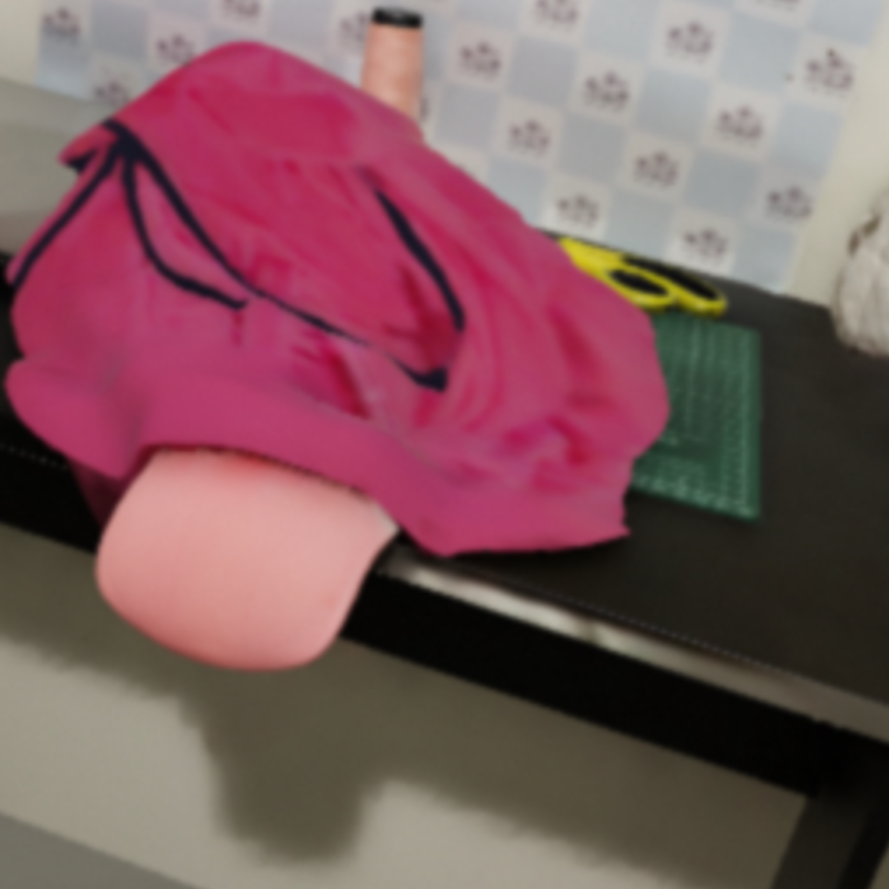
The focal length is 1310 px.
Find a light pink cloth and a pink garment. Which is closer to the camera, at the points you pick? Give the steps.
Light pink cloth: pixel (187, 579), depth ≈ 49.5 cm
Pink garment: pixel (138, 309), depth ≈ 58.6 cm
Compare the depths: 49.5 < 58.6
Closer: light pink cloth
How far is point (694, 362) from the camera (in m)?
0.744
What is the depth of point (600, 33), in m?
0.840
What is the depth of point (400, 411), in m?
0.587
